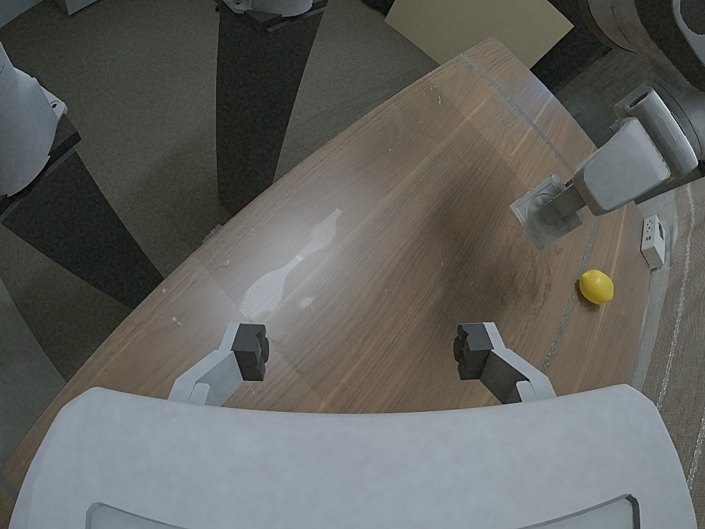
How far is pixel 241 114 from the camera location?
2.378ft

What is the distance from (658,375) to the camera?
48.2cm

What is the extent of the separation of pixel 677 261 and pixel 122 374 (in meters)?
1.116

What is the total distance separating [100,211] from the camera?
0.473 meters

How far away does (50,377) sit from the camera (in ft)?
2.642

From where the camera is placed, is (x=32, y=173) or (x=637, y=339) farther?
(x=637, y=339)

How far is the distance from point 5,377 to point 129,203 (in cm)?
79.2

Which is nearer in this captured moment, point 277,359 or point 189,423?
point 189,423

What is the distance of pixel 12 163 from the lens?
0.251 m

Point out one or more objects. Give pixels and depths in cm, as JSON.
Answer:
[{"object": "white power outlet box", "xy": [655, 234], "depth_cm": 66.2}, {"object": "yellow lemon", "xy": [588, 284], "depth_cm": 51.0}]

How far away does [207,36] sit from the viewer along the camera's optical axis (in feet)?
4.806

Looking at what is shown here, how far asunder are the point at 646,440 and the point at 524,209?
266mm

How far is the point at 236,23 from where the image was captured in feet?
1.666

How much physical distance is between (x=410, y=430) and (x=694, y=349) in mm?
751

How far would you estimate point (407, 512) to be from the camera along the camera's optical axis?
65 mm

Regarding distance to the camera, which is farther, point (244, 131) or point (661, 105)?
point (244, 131)

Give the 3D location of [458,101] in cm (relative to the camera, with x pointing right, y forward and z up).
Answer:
(19.4, 57.0, 29.8)

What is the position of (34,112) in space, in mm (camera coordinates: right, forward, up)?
(-370, 256, 177)
